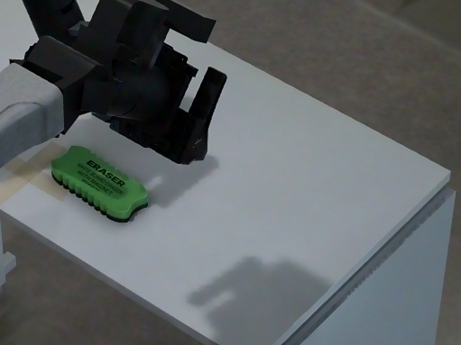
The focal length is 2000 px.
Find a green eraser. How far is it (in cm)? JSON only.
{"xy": [97, 189], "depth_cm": 238.5}
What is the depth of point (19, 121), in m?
1.80
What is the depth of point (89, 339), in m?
3.21
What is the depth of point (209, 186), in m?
2.41
